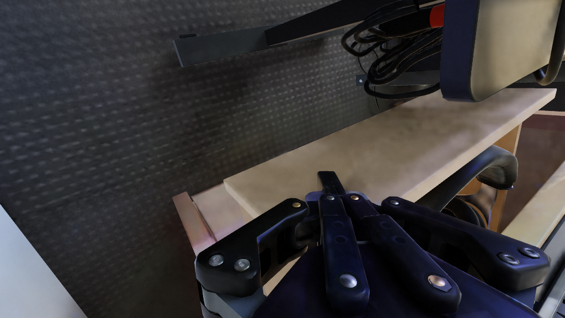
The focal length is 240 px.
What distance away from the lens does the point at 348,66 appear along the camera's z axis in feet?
3.430

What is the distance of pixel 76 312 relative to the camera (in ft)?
2.219

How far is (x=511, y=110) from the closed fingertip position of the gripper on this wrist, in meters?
0.247

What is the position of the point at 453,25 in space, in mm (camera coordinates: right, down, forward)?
(91, -71, 127)

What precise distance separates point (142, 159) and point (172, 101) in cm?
19.4

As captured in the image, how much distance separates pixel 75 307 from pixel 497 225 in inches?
40.53

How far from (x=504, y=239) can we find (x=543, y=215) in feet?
0.773

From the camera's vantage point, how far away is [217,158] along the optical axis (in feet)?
2.713

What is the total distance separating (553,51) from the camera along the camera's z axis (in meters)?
0.142

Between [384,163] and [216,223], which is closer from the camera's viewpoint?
[384,163]

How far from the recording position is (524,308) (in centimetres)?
6.7

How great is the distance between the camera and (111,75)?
619 millimetres

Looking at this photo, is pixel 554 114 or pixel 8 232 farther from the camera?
pixel 554 114

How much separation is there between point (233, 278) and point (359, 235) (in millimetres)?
57

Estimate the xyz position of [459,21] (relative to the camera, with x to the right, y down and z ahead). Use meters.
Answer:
(0.092, -0.072, 0.124)

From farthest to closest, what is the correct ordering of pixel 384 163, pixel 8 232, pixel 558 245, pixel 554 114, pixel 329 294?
1. pixel 554 114
2. pixel 8 232
3. pixel 558 245
4. pixel 384 163
5. pixel 329 294

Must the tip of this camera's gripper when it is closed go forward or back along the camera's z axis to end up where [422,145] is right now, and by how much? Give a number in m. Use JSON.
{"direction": "forward", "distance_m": 0.052}

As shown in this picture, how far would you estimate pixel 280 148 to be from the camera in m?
0.958

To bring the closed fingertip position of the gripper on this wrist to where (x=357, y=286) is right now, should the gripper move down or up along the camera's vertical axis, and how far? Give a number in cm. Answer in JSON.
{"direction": "down", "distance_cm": 1.8}

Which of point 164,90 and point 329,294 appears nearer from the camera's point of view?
point 329,294

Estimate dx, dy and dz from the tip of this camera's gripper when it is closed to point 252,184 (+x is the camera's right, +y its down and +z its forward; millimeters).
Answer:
(-57, 6, 44)

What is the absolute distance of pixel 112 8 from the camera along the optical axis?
59.0cm

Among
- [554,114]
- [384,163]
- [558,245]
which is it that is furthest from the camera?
[554,114]

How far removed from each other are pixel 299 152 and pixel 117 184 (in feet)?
2.151

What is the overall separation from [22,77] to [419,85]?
5.290 feet

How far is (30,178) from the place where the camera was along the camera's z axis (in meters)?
0.585

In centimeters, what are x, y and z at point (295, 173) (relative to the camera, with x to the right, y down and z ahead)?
(1.2, 1.3, 21.8)
